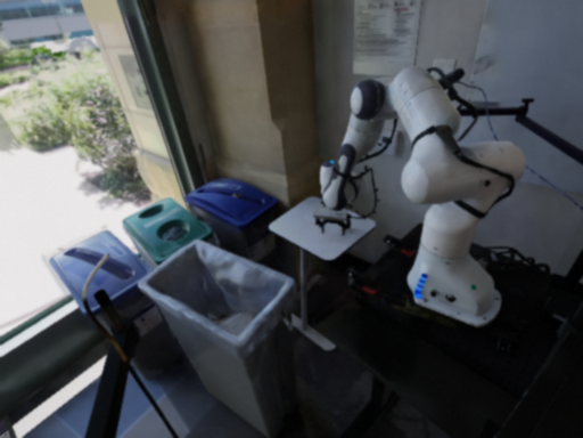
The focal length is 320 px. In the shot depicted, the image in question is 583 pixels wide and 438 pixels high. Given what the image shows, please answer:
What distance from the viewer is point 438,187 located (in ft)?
2.021

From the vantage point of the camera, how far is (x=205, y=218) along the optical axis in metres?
1.810

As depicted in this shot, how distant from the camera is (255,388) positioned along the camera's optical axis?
106.7cm

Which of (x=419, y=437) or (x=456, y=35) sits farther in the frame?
(x=419, y=437)

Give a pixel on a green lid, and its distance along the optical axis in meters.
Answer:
[202, 232], 1.479 meters

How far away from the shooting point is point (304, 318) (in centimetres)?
171.4

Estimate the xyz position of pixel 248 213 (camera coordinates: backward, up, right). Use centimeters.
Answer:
(-162.7, 2.6, -21.8)

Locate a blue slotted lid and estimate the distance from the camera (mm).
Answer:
(223, 208), 1644 mm

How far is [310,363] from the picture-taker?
5.294ft

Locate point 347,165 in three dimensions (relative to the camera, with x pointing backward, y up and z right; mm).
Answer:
(-1041, 173, 184)

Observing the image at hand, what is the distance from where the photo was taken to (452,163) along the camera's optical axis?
2.017 feet

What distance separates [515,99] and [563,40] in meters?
0.200

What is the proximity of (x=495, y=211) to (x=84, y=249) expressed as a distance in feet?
6.006

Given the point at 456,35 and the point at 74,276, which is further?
the point at 74,276

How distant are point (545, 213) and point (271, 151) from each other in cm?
121.1

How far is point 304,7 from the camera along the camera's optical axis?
1.395 meters

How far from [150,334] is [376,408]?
1.051 metres

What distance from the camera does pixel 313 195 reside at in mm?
1860

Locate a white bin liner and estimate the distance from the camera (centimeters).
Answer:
(207, 293), 126.8 centimeters

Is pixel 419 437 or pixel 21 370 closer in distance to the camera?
pixel 419 437
